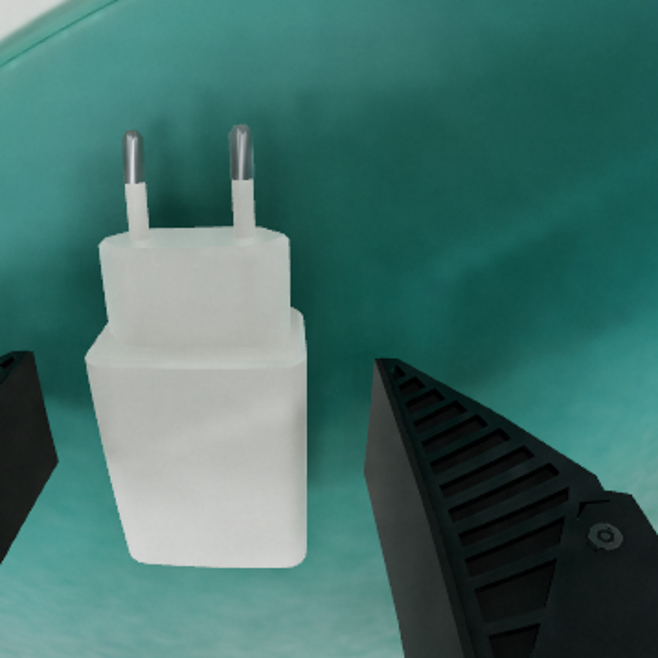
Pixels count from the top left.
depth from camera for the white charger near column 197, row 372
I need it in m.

0.088

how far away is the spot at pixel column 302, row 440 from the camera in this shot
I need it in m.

0.098

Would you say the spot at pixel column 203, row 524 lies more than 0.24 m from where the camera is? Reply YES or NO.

NO

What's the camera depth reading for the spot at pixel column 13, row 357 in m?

0.090

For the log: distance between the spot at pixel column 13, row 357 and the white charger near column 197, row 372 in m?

0.037

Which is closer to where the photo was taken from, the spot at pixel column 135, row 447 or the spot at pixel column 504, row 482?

spot at pixel column 504, row 482

